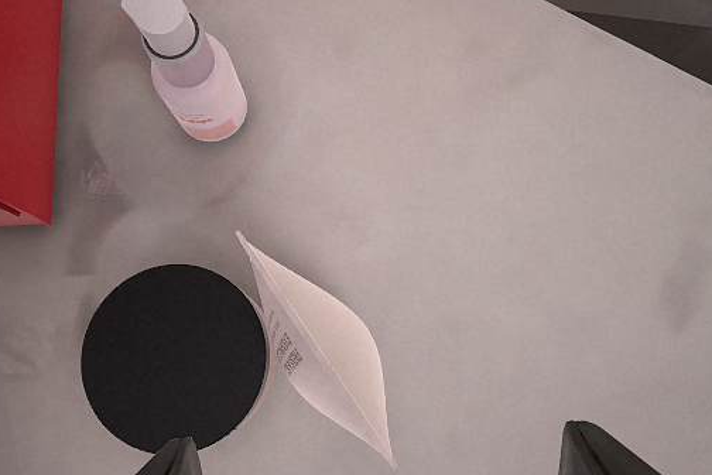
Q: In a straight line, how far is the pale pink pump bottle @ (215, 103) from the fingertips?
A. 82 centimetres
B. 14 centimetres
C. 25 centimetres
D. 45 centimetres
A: C
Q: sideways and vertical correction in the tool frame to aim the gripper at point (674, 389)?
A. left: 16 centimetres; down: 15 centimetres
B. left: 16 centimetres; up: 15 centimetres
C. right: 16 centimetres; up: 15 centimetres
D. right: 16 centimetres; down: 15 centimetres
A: D
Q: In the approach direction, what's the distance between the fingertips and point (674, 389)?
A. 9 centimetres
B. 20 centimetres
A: B
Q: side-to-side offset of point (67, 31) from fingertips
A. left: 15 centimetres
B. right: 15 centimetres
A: A
